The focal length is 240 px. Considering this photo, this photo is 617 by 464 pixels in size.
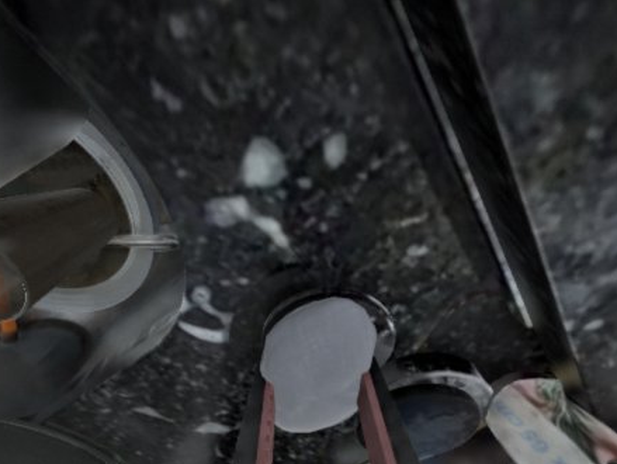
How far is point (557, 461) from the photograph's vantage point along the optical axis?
12.0cm

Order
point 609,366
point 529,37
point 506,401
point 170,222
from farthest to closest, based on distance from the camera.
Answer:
point 170,222
point 506,401
point 609,366
point 529,37

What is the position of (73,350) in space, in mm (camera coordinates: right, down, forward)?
(-252, 128, 233)

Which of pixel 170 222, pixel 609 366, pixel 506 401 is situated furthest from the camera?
pixel 170 222

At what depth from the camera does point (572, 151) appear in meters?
0.073

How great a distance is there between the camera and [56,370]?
8.37 inches

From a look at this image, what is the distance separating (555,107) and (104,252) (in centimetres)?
31.0

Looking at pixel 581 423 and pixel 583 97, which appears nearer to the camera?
pixel 583 97

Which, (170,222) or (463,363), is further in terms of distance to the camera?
(170,222)

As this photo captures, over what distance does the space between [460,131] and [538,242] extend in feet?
0.148

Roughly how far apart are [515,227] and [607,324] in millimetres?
61

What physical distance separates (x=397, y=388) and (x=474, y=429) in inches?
2.24

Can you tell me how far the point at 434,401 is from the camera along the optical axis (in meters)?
0.121

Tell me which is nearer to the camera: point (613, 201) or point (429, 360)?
point (613, 201)

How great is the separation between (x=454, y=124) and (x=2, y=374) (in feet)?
1.309

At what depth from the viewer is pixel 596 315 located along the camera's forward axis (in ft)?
0.325

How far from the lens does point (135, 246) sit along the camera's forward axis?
210 millimetres

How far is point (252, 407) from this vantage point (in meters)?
0.077

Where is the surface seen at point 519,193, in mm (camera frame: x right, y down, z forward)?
(63, -11, 78)

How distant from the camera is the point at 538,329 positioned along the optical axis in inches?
4.98

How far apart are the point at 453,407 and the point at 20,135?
0.240 m

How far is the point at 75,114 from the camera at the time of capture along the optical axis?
0.143 metres

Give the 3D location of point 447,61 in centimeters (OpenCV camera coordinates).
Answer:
(3.8, -4.6, 7.2)
